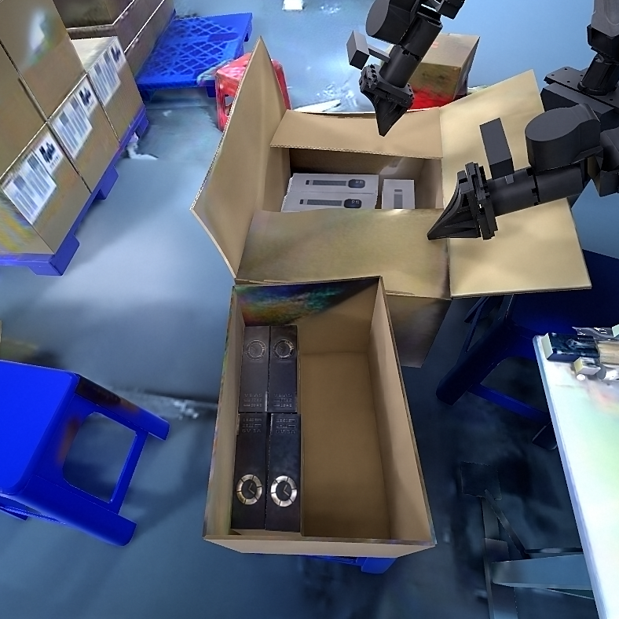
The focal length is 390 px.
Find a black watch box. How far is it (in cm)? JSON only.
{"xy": [287, 485], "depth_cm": 52.1}
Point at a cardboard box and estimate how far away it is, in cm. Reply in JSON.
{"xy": [382, 520], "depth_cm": 59.5}
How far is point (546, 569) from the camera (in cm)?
68.2
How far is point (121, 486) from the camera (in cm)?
102.2
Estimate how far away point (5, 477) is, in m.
0.74
